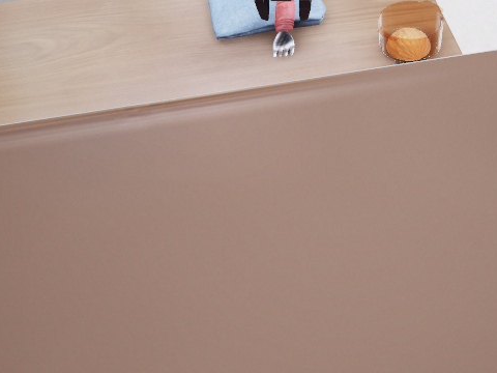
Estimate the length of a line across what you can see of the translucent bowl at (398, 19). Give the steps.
Actual size ≈ 8.0 cm
Opposite edges: (379, 33), (441, 30)
Apparent size = √((441 - 379)² + (33 - 30)²) = 62 px
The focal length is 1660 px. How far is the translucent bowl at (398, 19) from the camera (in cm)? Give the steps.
Distance = focal length × actual size / apparent size = 1660 × 8.0 / 62 = 214.2 cm
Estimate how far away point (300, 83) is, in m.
1.925
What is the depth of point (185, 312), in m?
1.655
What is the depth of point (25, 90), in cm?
209.7
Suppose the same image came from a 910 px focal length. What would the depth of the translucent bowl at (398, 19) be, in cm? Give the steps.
Distance = focal length × actual size / apparent size = 910 × 8.0 / 62 = 117.4 cm
